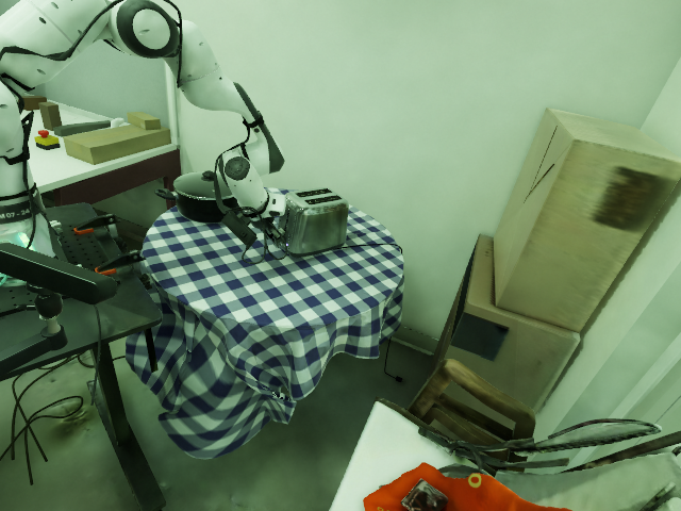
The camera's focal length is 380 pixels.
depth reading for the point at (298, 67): 1.6m.
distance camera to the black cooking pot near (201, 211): 1.4m.
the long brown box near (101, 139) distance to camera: 1.7m.
